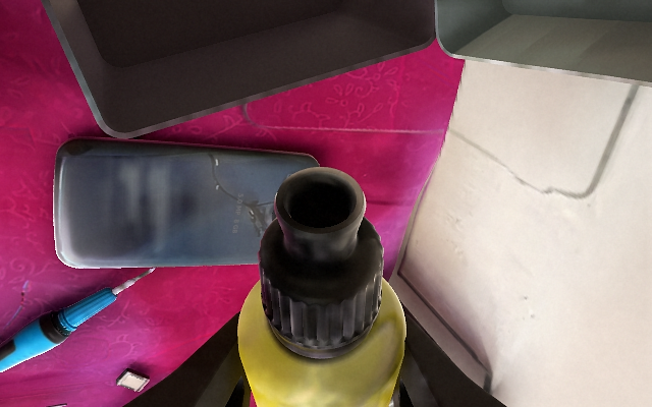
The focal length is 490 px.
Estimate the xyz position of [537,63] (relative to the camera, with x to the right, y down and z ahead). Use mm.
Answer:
(63, -42, 147)

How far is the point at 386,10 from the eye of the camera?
0.197 m

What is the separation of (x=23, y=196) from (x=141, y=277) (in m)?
0.064

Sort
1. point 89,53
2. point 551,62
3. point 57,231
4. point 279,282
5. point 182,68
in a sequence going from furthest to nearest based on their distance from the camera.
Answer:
point 57,231 → point 182,68 → point 89,53 → point 551,62 → point 279,282

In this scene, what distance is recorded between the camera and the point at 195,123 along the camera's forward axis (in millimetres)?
231

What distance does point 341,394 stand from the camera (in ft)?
0.287

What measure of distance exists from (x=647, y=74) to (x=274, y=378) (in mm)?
118

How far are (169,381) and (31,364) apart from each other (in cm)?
22.7

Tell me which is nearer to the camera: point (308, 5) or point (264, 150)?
point (308, 5)

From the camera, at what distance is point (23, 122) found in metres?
0.203

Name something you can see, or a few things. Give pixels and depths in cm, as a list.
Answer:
- blue screwdriver (39, 341): 23.3 cm

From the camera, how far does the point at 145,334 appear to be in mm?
274

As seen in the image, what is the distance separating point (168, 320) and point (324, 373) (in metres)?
0.211

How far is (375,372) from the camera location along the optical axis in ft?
0.293

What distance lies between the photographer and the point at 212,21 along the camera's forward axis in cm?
21.0

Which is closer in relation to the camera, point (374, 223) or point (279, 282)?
point (279, 282)

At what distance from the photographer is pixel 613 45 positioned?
0.456ft

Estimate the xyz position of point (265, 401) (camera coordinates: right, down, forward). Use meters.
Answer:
(-0.012, 0.039, 0.095)
